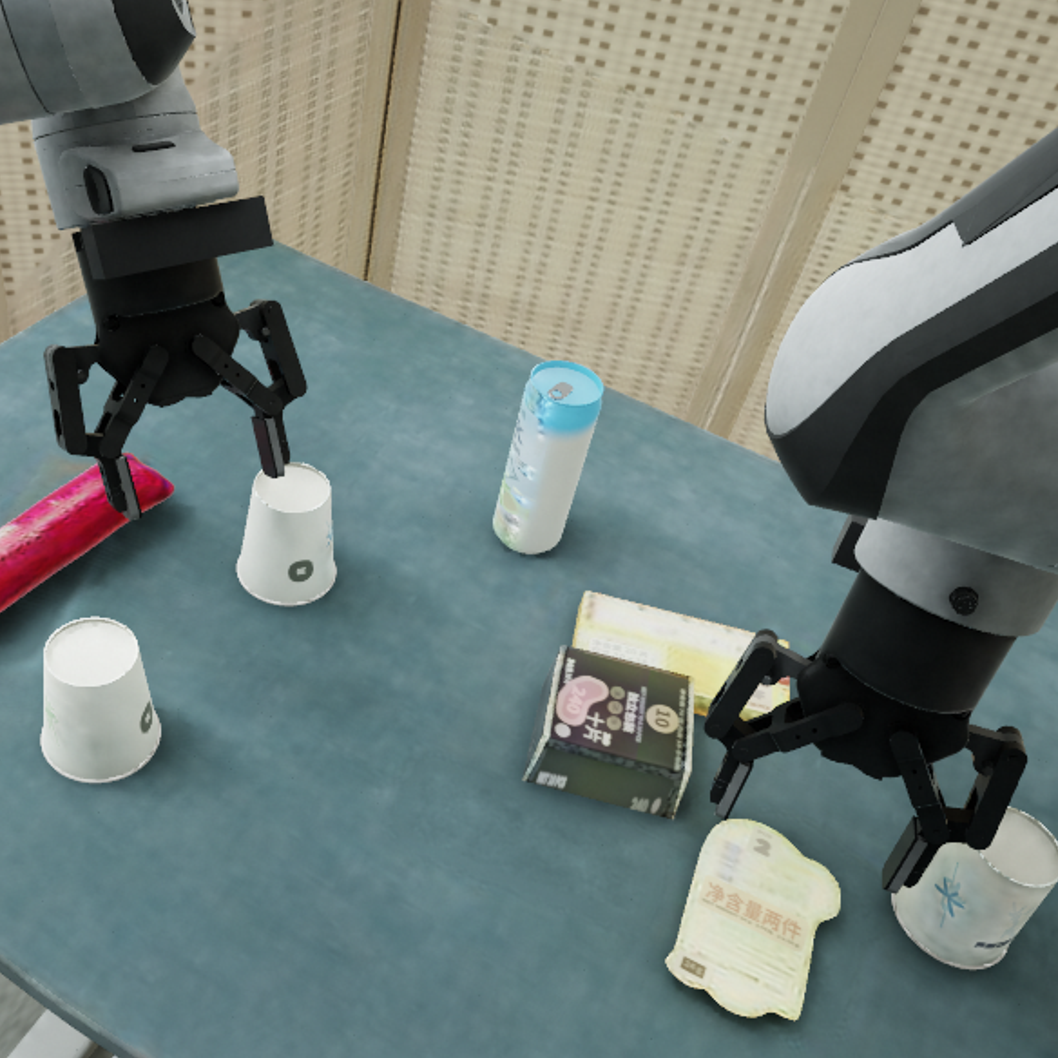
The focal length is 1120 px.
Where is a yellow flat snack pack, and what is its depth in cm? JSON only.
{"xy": [730, 923], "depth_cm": 64.5}
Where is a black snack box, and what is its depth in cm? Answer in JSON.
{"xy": [589, 716], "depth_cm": 69.7}
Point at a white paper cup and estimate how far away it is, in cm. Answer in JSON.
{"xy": [95, 656], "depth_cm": 64.1}
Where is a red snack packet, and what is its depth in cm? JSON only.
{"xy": [2, 557], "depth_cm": 73.0}
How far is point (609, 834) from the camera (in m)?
0.694
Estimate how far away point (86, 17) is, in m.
0.466
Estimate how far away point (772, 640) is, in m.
0.569
